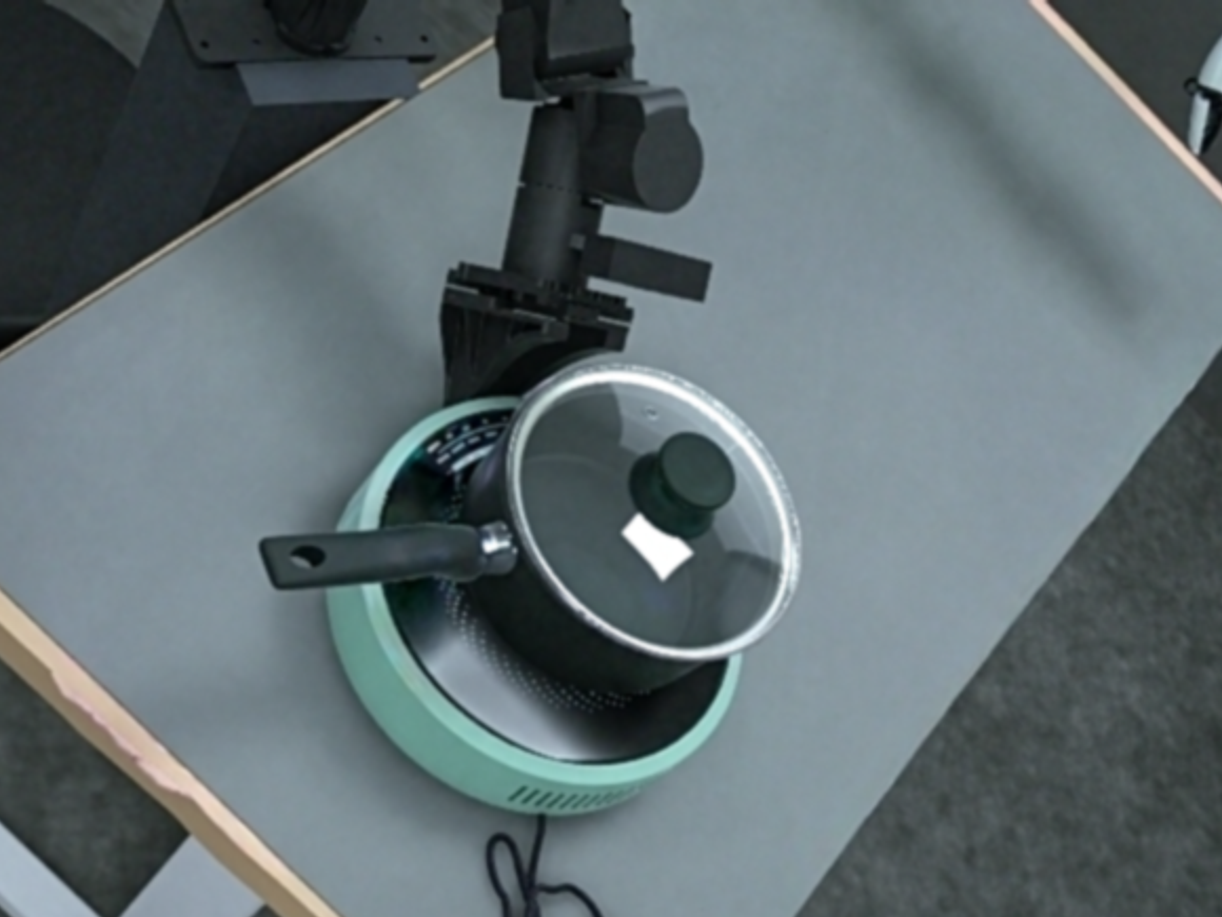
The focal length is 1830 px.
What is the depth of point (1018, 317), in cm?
157.2
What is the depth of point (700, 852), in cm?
120.0
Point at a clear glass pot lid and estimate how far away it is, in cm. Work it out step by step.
Location: (660, 502)
Edges: (535, 393), (771, 629)
Apparent size = √((771 − 535)² + (629 − 393)²) = 334 px
Physical size ≈ 19.7 cm
Depth = focal length × physical size / apparent size = 1830 × 19.7 / 334 = 107.9 cm
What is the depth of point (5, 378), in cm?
110.9
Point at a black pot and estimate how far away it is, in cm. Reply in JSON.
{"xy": [485, 540], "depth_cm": 103.6}
